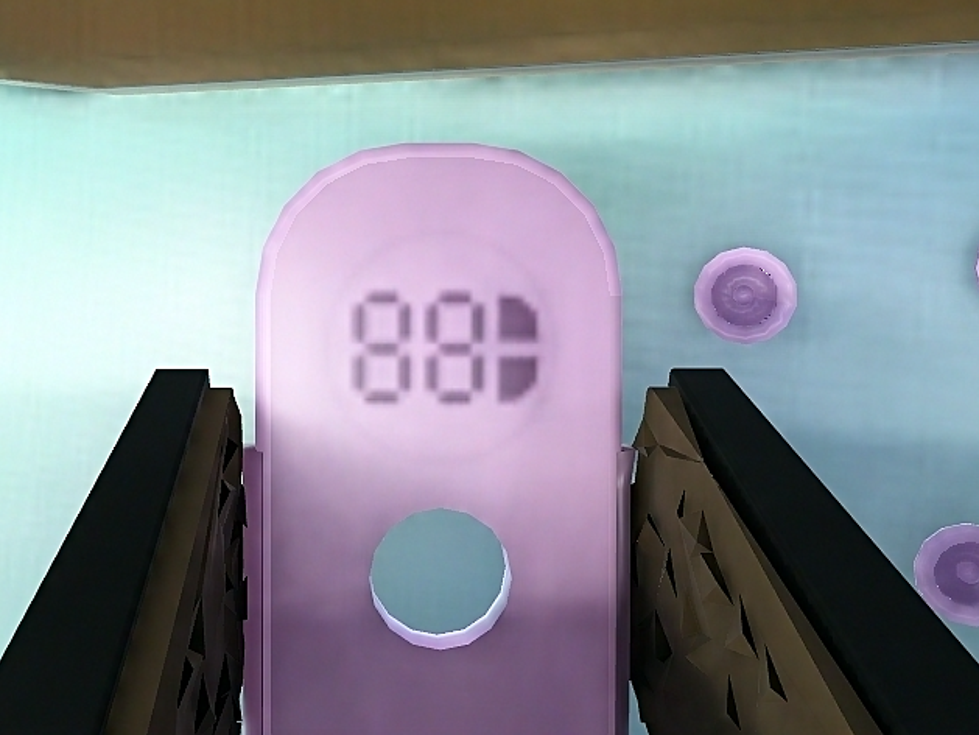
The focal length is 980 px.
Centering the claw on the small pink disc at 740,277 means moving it 4.0 cm right and 0.3 cm up.
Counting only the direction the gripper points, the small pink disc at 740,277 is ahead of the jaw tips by 4.4 cm.
